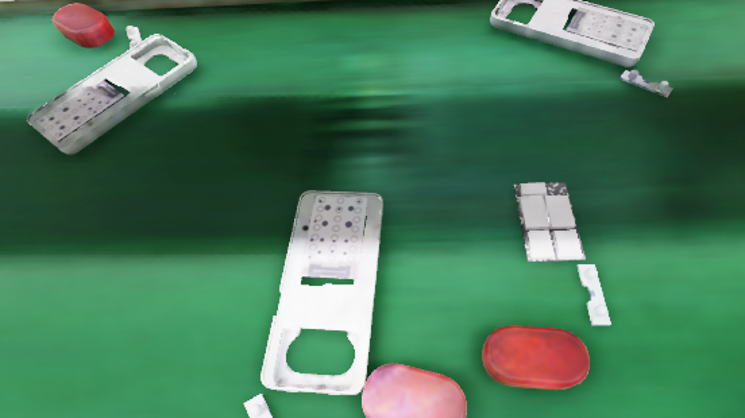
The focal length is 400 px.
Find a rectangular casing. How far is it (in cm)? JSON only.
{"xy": [128, 66], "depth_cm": 35.7}
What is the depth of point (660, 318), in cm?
24.6
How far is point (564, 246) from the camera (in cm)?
26.5
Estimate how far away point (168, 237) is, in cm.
28.6
